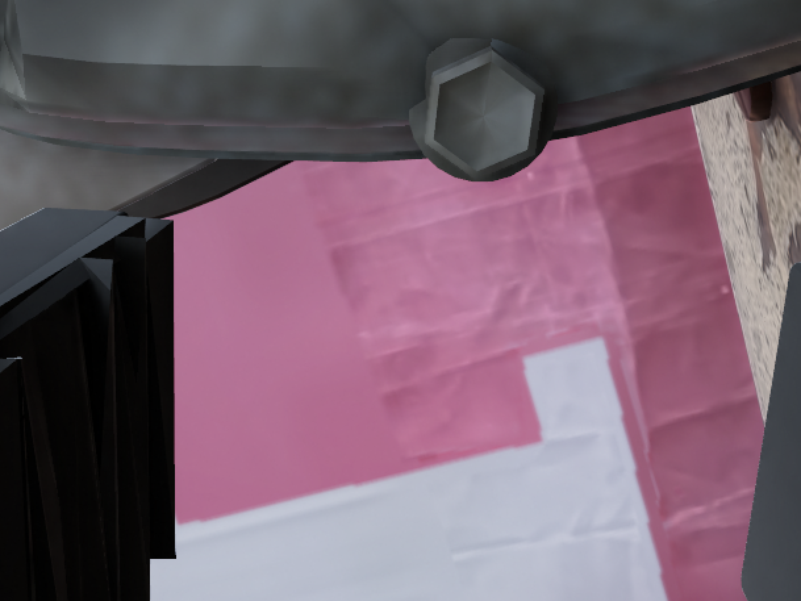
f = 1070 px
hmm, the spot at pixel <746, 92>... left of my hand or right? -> Right.
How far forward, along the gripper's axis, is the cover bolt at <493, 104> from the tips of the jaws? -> 3.1cm.
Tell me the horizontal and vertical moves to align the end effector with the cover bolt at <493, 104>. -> Right by 0.3cm, up by 2.0cm.
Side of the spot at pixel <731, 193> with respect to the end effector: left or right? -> Right.
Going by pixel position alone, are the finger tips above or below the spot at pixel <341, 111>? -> Below.
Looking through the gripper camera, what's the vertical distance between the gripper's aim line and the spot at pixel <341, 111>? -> Up by 1.9cm.
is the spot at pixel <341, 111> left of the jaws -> Yes.
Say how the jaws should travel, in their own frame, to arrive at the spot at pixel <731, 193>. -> Right by 12.8cm, down by 6.7cm, forward by 42.6cm.
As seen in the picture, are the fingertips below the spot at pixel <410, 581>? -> No.
